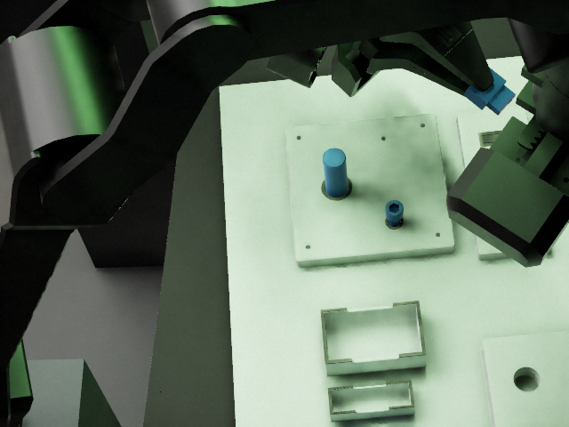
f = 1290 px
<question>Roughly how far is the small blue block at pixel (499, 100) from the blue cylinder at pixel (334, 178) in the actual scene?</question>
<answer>About 13.3 cm</answer>
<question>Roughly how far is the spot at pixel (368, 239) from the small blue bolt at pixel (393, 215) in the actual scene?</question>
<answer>About 2.7 cm</answer>
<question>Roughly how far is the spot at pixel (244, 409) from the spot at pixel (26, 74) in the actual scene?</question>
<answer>About 36.3 cm</answer>
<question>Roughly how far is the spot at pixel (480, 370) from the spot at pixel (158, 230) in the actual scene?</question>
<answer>About 69.3 cm</answer>
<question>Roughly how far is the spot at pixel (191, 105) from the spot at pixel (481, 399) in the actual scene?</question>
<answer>About 38.4 cm</answer>
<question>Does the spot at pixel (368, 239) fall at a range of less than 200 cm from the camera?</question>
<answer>Yes</answer>
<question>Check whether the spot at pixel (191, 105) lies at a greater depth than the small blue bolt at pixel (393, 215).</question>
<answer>No</answer>
